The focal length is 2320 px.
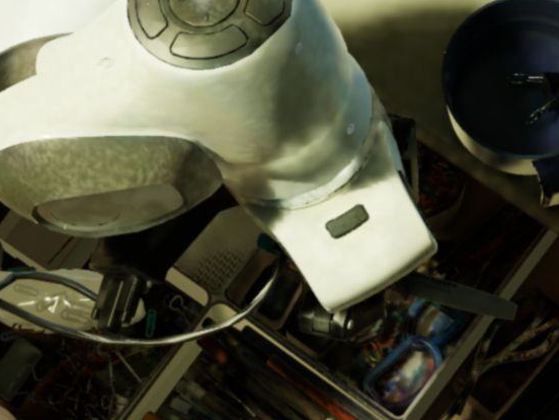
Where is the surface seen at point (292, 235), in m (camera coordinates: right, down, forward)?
(0.006, 0.012, 1.116)

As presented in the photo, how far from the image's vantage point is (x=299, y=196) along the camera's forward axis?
1106 millimetres

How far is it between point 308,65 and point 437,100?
452 mm

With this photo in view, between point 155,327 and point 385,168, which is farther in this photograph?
point 155,327

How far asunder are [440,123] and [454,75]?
0.103 ft

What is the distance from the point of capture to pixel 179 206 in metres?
1.080

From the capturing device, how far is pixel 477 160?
4.785 ft

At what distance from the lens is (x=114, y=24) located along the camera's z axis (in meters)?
1.024

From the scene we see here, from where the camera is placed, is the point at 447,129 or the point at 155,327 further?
the point at 155,327

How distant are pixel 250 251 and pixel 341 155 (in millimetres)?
566

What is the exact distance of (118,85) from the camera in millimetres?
1027

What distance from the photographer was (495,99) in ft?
4.804

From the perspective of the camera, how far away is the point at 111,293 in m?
1.174

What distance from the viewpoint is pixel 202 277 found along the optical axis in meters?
1.654

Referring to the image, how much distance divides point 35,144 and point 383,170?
17.4cm

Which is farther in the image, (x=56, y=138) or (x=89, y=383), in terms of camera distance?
(x=89, y=383)

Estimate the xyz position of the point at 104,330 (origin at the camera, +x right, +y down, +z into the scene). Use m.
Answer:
(-0.088, 0.061, 1.172)
